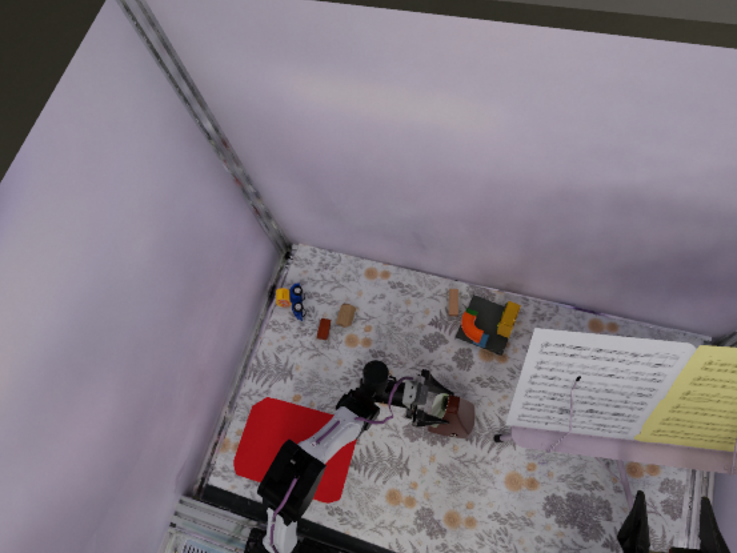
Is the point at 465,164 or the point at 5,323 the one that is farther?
the point at 465,164

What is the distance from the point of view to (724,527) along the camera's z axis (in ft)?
4.383

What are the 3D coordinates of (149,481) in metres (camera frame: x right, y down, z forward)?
(-0.500, 0.469, 1.355)

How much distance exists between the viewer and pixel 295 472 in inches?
43.90

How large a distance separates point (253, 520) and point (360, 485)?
0.920ft

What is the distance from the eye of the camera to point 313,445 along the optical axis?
1.159 m

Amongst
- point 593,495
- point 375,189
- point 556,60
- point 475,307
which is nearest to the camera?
point 556,60

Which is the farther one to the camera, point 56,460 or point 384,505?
point 384,505

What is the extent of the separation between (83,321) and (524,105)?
80.9cm

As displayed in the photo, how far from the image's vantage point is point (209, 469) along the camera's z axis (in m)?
1.587

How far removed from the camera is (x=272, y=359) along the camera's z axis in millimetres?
1631

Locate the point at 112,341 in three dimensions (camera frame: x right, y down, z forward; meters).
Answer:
(-0.478, 0.122, 1.101)

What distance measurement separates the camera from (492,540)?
1.400 metres

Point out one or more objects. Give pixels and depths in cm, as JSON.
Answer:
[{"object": "metronome", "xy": [455, 411], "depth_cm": 132.5}, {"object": "white sheet music", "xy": [621, 368], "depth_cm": 84.6}, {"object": "tripod stand", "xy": [729, 459], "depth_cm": 98.1}]

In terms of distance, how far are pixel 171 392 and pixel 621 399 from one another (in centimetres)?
94.9

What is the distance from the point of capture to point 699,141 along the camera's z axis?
2.886 feet

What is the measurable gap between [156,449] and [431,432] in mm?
659

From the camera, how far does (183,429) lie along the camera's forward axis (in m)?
1.455
